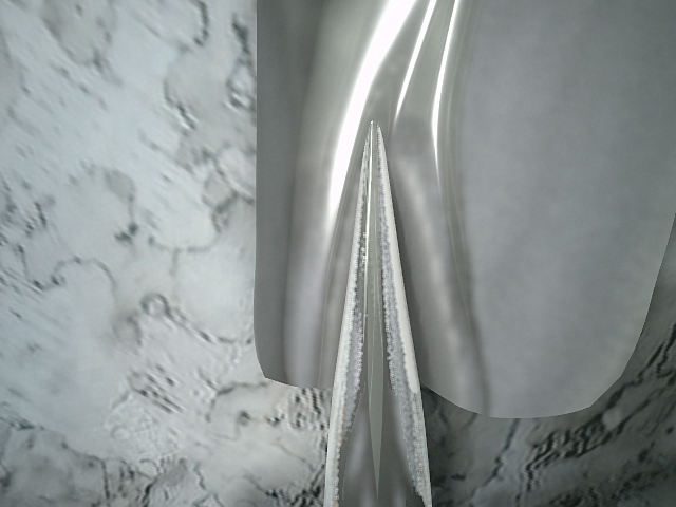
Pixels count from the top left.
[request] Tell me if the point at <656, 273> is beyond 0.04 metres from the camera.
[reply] Yes
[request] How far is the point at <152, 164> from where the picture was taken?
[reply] I'd estimate 0.079 metres.
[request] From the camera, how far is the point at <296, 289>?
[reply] Estimated at 0.073 metres.
